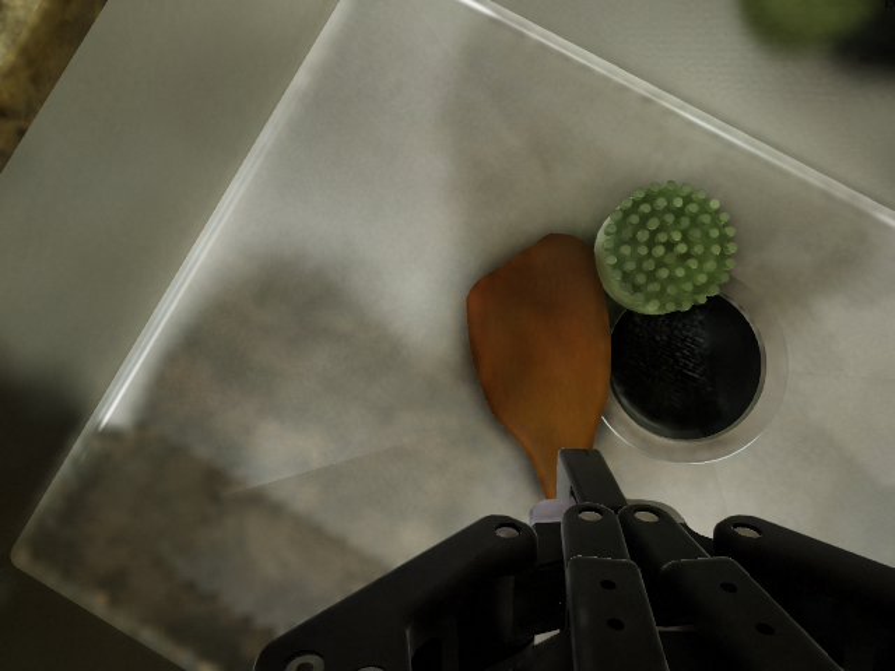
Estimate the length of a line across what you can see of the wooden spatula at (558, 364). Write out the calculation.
Real size ≈ 7.1 cm
Endpoints: (478, 378), (611, 356)
Apparent size = sqrt((611 - 478)^2 + (378 - 356)^2) = 135 px
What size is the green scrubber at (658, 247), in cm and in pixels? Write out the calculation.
Real size ≈ 6.5 cm
Endpoints: (595, 257), (731, 236)
Apparent size = sqrt((731 - 595)^2 + (257 - 236)^2) = 138 px
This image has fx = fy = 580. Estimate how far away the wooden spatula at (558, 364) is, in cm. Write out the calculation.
Depth = focal length * real size / apparent size = 580 * 7.1 / 135 = 30.5 cm
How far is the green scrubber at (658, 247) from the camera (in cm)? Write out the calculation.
Depth = focal length * real size / apparent size = 580 * 6.5 / 138 = 27.3 cm
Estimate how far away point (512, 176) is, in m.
0.319
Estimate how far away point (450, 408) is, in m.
0.313
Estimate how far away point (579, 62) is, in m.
0.318
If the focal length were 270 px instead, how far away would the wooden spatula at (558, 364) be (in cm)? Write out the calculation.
Depth = focal length * real size / apparent size = 270 * 7.1 / 135 = 14.2 cm
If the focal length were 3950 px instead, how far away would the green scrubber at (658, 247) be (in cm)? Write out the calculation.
Depth = focal length * real size / apparent size = 3950 * 6.5 / 138 = 186.1 cm
